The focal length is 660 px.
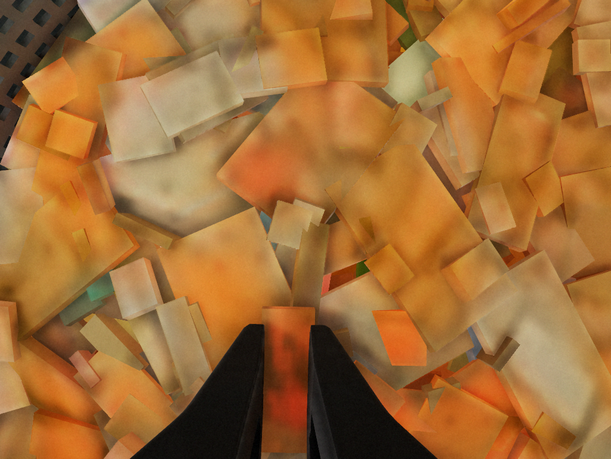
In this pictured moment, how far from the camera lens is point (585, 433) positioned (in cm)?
13.6

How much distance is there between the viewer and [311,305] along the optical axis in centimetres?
12.6

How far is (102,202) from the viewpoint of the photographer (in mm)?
128

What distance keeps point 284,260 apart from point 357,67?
4.4 cm

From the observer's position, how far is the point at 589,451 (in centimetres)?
13.6

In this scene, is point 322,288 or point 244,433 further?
point 322,288

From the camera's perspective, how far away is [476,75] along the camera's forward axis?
0.478 feet

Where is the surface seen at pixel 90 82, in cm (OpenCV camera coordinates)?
(-4.3, -2.9, 13.3)

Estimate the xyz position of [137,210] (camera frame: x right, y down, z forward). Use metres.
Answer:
(-0.035, -0.004, 0.138)

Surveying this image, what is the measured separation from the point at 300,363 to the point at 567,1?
100mm

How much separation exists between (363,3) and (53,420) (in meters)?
0.108

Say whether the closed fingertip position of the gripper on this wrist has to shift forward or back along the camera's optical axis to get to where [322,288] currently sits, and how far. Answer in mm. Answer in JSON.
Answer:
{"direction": "forward", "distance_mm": 21}

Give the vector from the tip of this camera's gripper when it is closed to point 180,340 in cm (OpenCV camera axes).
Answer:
(-2.0, 0.0, 1.1)

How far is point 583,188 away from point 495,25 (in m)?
0.041

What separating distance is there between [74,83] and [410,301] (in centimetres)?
8.0

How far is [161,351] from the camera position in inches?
5.14

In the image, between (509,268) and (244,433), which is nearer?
(244,433)

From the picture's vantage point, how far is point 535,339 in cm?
13.6

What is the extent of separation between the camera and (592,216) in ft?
0.481

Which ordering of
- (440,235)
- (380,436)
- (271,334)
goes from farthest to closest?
1. (440,235)
2. (271,334)
3. (380,436)

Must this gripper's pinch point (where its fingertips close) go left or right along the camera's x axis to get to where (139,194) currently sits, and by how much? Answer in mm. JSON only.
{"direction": "left", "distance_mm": 31}

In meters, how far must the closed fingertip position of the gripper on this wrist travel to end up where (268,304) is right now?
0.015

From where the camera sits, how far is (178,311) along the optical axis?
0.416 feet

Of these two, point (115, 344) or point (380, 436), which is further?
point (115, 344)

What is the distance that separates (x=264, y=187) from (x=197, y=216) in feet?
0.055

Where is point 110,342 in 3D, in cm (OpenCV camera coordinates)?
(-3.9, 2.3, 13.4)

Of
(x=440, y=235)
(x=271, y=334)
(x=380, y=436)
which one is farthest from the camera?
(x=440, y=235)
